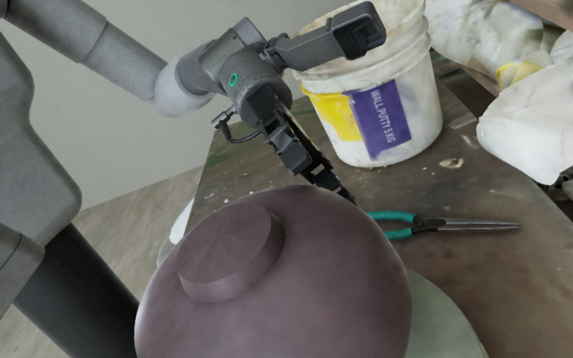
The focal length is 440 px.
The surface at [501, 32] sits 56 cm from the camera.
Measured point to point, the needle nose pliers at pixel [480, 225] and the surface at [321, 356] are 32 cm apart.
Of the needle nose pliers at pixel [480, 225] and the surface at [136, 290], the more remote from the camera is the surface at [136, 290].
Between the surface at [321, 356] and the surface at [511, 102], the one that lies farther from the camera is the surface at [511, 102].
